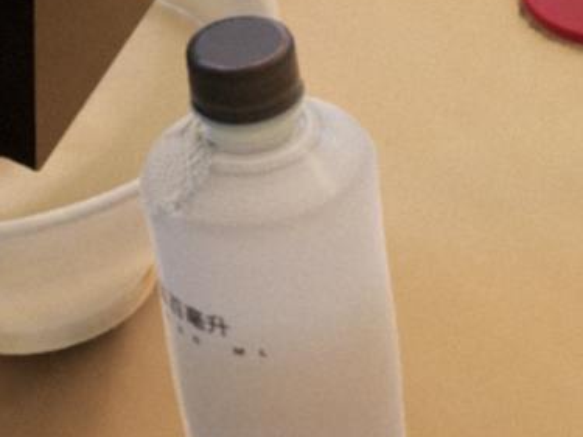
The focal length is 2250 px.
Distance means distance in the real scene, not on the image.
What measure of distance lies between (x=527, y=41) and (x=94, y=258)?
26.0 cm

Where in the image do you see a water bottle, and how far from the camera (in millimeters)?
(258, 285), 588 millimeters

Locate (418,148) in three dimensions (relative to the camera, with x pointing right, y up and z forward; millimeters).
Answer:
(48, 27, 856)

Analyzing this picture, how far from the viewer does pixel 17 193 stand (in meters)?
0.73

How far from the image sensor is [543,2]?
3.006ft

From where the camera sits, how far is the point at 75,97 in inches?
14.59

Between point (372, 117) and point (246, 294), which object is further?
point (372, 117)

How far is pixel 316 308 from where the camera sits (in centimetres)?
59.7

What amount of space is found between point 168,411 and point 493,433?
110 millimetres

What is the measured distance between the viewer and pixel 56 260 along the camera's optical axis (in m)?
0.71

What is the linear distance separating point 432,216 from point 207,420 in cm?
21.5

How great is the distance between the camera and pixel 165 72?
77.8cm

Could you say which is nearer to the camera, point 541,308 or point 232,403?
point 232,403

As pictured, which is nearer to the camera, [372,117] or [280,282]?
[280,282]

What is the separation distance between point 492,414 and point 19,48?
0.42 m

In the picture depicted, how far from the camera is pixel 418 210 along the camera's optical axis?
825mm

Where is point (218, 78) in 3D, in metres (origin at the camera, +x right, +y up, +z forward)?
(-0.019, 0.036, 0.571)

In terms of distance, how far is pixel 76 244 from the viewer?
70.6cm
